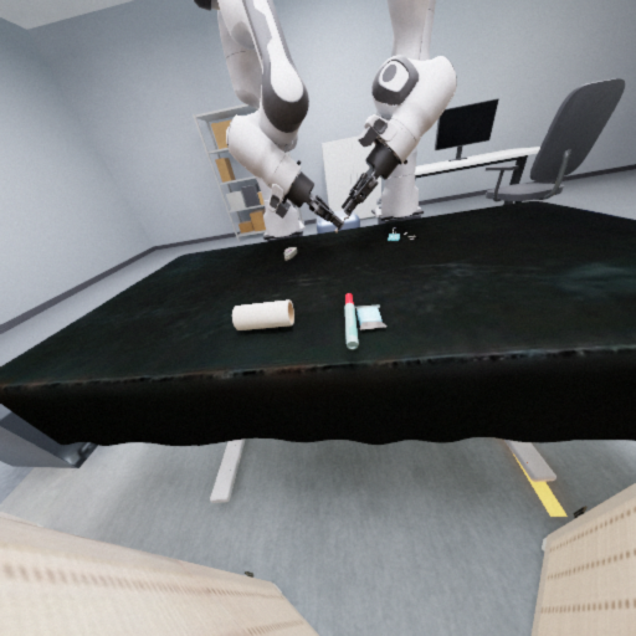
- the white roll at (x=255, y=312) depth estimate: 14.9 in
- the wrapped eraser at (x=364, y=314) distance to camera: 14.6 in
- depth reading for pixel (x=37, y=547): 6.8 in
